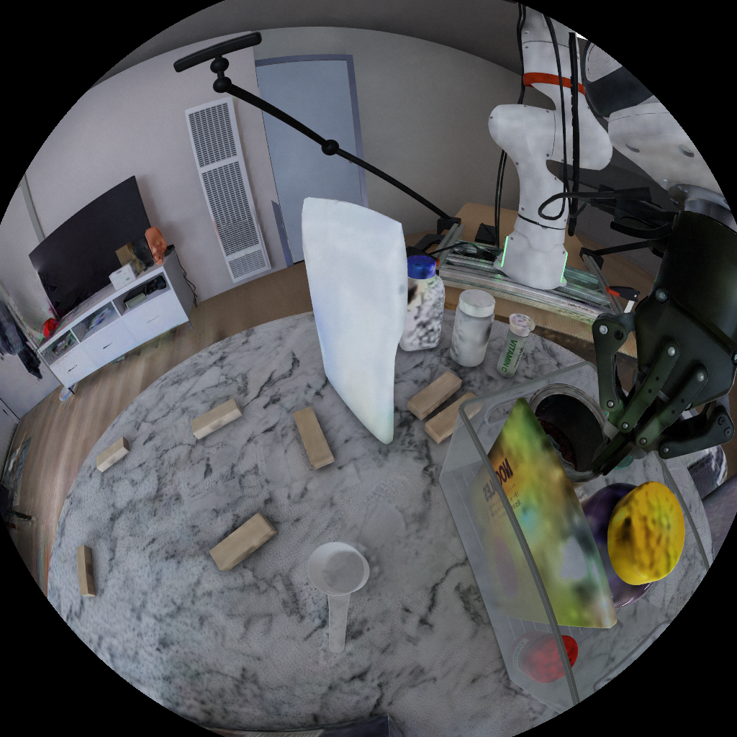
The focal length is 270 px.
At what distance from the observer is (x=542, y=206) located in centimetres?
18.3

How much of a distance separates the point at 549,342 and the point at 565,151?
0.309 metres

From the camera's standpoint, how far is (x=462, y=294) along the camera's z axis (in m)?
0.323

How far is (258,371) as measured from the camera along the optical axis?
1.314ft

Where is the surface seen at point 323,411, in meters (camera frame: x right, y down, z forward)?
(-0.057, 0.054, 0.338)

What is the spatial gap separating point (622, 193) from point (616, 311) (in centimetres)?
54.9

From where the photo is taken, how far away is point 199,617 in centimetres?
15.5

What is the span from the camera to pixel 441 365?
376 millimetres

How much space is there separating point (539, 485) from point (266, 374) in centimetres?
37.3

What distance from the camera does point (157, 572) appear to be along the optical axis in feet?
0.600

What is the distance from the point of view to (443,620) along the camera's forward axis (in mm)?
160

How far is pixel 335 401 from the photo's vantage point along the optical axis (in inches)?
13.71

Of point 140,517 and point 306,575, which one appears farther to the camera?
point 140,517

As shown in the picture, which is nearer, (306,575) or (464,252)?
(306,575)

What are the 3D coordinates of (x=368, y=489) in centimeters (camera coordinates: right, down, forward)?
(0.0, 12.4, 26.3)

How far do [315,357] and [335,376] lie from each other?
97 mm

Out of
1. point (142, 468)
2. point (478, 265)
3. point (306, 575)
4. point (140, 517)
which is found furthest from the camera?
point (478, 265)
